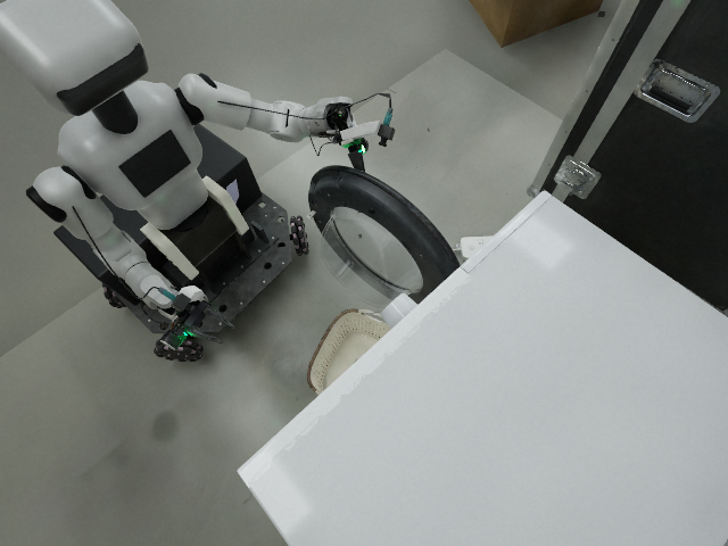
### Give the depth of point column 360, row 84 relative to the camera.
79.6 inches

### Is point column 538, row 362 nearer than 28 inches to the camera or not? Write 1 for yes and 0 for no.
1

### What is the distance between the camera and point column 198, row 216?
43.2 inches

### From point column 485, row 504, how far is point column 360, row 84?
76.6 inches

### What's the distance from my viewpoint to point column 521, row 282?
23.4 inches

